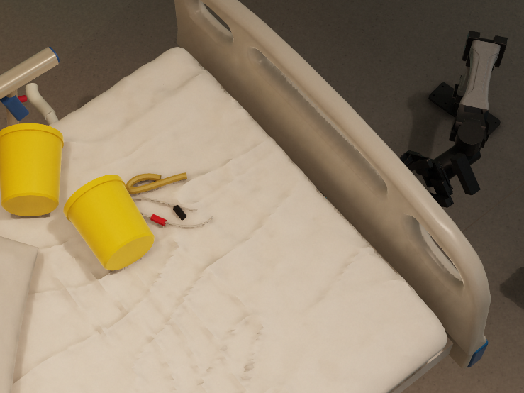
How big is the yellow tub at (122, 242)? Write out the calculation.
True size ≈ 17.6 cm
Opposite edges: (84, 184), (135, 260)
Apparent size = √((135 - 84)² + (260 - 184)²) = 92 px
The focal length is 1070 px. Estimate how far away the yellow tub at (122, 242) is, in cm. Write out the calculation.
Depth = focal length · true size / apparent size = 1070 · 17.6 / 92 = 204.7 cm
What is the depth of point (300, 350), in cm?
194.3
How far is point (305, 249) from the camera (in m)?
2.037
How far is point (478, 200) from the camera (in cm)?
280.0
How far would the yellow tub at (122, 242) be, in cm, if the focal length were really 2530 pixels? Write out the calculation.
Depth = focal length · true size / apparent size = 2530 · 17.6 / 92 = 484.0 cm
